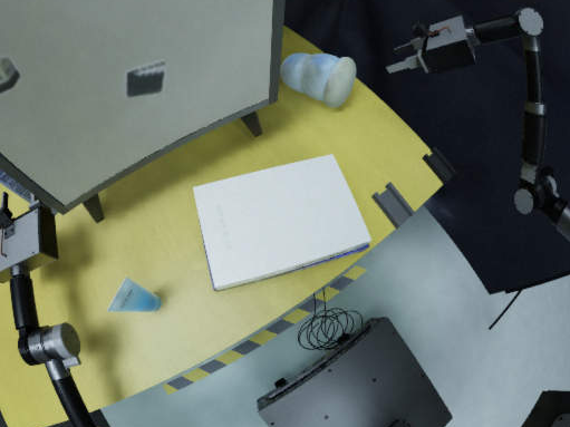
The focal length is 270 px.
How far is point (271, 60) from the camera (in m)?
0.349
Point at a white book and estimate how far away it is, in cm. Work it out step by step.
Pixel: (276, 229)
Opposite edges: (204, 239), (354, 201)
Size in pixels = √((354 − 204)² + (239 − 201)²) = 155 px
Physical size ≈ 24.5 cm
Distance = focal length × physical size / size in pixels = 270 × 24.5 / 155 = 42.7 cm
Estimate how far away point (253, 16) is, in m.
0.268
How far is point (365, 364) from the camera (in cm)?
67.7
